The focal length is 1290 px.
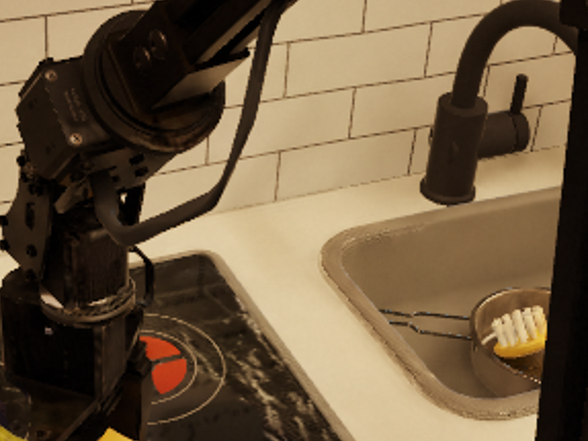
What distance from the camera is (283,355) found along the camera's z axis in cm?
69.1

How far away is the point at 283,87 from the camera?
2.570 ft

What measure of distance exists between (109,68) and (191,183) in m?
0.384

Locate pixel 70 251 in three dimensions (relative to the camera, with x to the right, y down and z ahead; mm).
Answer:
(-85, 12, 487)

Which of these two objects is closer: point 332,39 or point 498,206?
point 332,39

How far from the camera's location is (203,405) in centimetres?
65.2

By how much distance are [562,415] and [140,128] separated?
173mm

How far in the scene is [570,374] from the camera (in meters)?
0.300

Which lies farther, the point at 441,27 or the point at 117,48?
the point at 441,27

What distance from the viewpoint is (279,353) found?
2.270 feet

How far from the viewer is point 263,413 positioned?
25.63 inches

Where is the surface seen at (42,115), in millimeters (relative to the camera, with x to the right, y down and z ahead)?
(-82, -34, 414)

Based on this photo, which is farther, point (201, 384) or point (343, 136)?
point (343, 136)

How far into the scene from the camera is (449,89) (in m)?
0.844

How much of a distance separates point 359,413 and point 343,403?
0.011 m

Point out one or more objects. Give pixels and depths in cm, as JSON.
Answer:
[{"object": "yellow brush", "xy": [533, 333], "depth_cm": 79.7}]

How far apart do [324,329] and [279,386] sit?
62 mm

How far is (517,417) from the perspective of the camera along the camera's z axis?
2.202 ft
